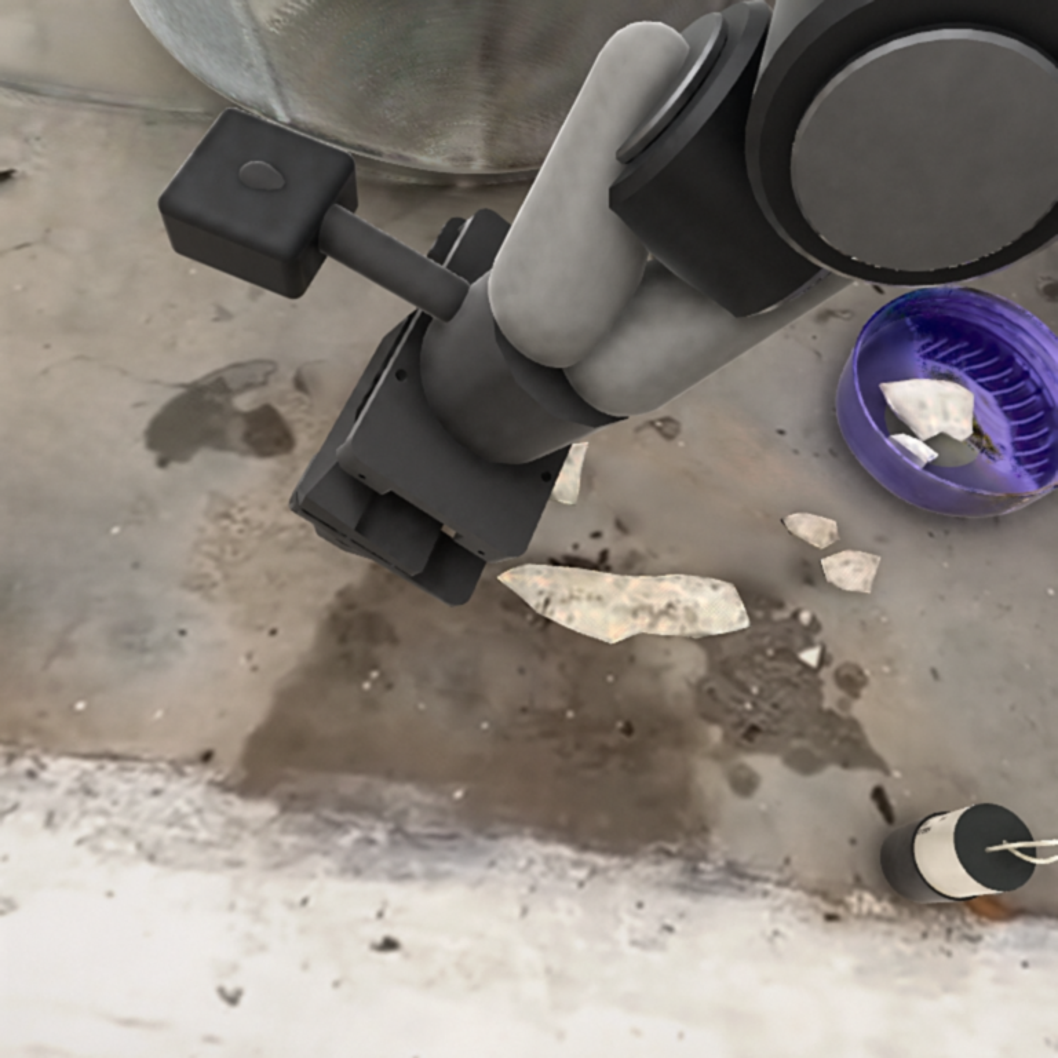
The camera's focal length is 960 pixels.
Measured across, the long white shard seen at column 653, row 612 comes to 2.7 cm.
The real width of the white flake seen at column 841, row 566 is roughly 2.4 cm.
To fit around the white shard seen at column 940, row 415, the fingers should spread 3.8 cm.
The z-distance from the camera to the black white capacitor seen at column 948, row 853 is 30.8 cm.
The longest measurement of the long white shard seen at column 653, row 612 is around 9.2 cm.
